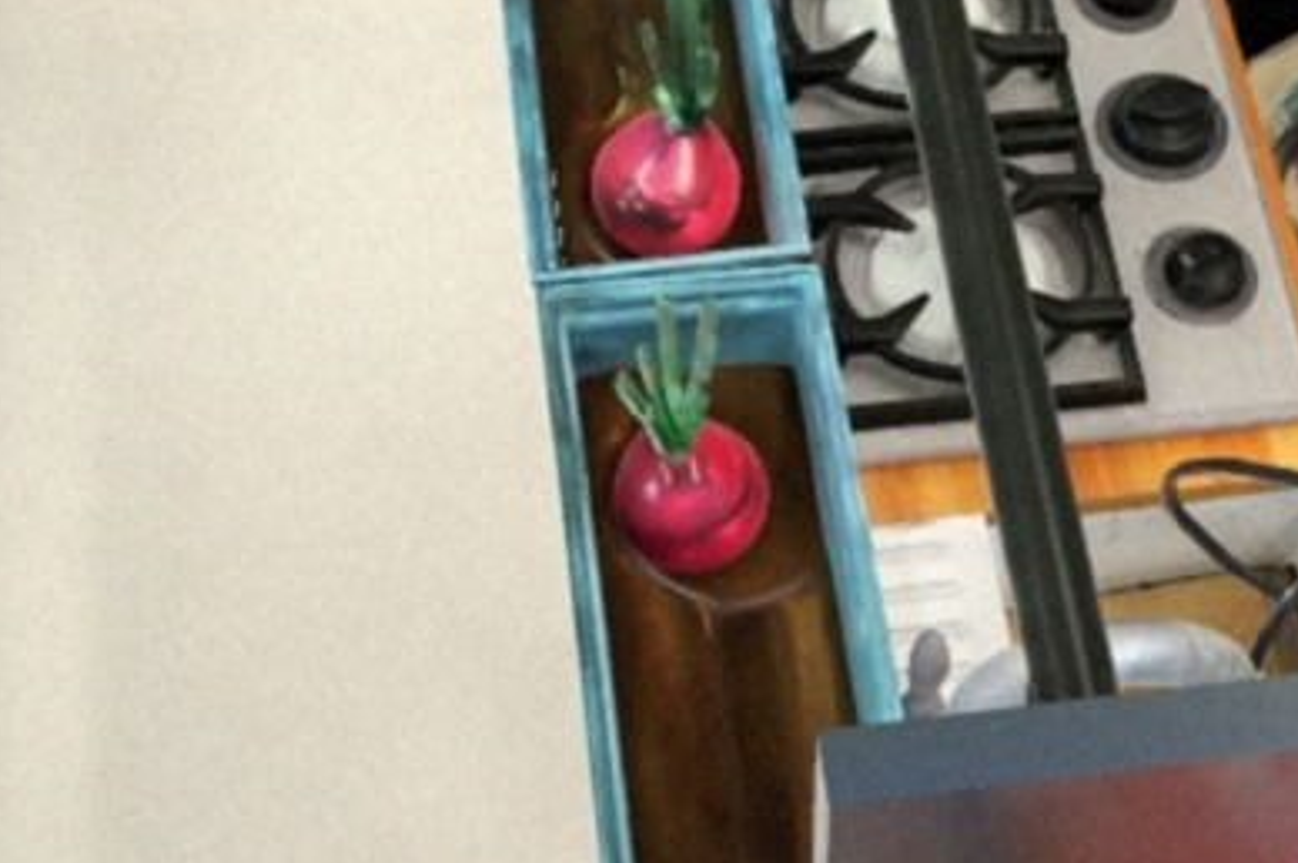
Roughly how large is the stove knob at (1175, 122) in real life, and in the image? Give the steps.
Real size ≈ 4.7 cm
Edges: (1108, 122), (1216, 122)
Size in pixels = 1216 − 1108 = 108 px
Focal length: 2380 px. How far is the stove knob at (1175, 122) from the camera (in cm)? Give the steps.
Distance = focal length × real size ÷ size in pixels = 2380 × 4.7 ÷ 108 = 103.6 cm
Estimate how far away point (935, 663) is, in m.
0.833
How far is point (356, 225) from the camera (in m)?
1.729
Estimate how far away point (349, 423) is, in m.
1.650
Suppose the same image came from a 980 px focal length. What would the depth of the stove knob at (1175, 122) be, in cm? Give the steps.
Distance = focal length × real size ÷ size in pixels = 980 × 4.7 ÷ 108 = 42.6 cm
